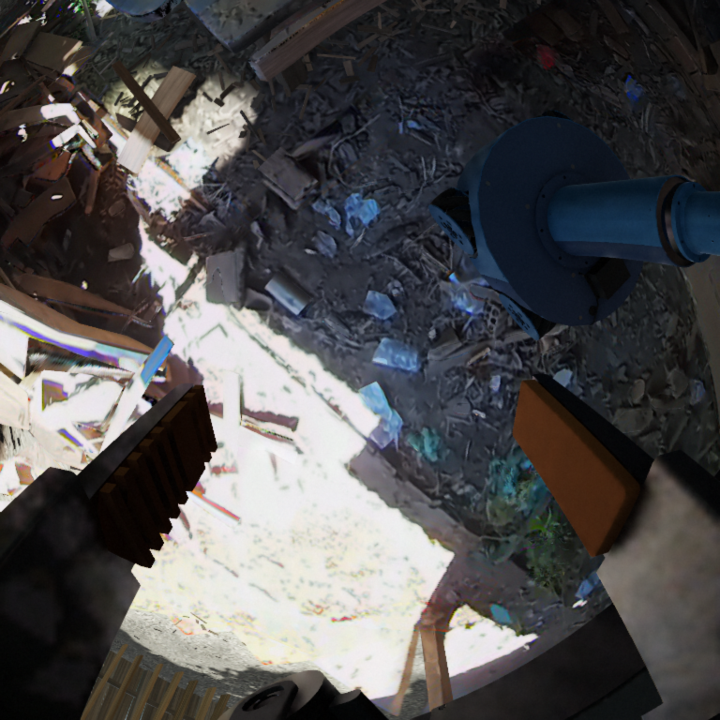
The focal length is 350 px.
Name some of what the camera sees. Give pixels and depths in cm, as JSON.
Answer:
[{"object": "dark grey block", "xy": [230, 292], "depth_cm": 101.2}]

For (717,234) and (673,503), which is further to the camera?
(717,234)

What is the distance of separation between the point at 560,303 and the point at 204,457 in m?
0.940

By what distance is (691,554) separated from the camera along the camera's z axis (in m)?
0.023

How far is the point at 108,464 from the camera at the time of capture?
0.042 metres

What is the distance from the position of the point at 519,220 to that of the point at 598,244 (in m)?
0.215

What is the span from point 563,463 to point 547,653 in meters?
0.129

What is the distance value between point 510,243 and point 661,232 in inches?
15.39

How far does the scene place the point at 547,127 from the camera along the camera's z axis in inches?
25.96

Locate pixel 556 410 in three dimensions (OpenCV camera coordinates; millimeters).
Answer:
(36, 9, 57)

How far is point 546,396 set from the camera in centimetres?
6.2

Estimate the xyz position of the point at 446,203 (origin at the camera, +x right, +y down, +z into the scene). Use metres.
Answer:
(0.224, -0.404, 0.832)

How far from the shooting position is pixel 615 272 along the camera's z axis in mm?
738

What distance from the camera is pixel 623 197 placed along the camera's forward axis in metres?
0.460

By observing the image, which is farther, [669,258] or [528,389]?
[669,258]

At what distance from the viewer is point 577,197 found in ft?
2.000

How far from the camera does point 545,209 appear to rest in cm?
72.3
